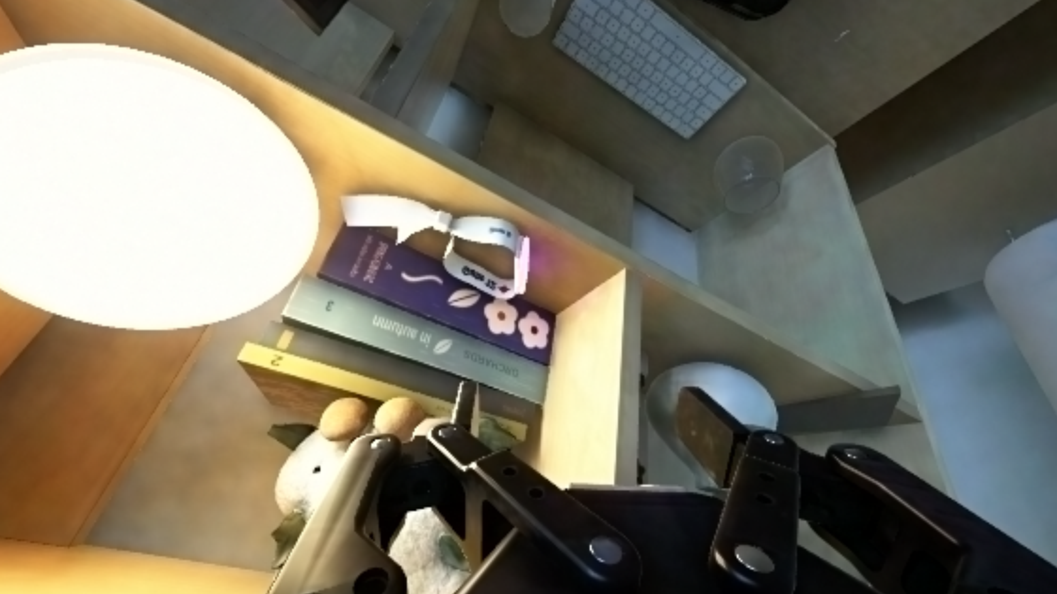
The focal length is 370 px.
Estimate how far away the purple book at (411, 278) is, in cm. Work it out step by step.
True span ≈ 19.2 cm
Endpoints: (330, 247), (553, 334)
Span in pixels = √((553 - 330)² + (334 - 247)²) = 239 px
Depth = focal length × true span / span in pixels = 370 × 19.2 / 239 = 29.7 cm
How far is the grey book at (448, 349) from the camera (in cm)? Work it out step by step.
True span ≈ 20.4 cm
Endpoints: (290, 297), (548, 383)
Span in pixels = √((548 - 290)² + (383 - 297)²) = 272 px
Depth = focal length × true span / span in pixels = 370 × 20.4 / 272 = 27.7 cm
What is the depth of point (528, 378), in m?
0.304
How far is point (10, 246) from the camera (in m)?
0.162
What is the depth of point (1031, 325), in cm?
58.0
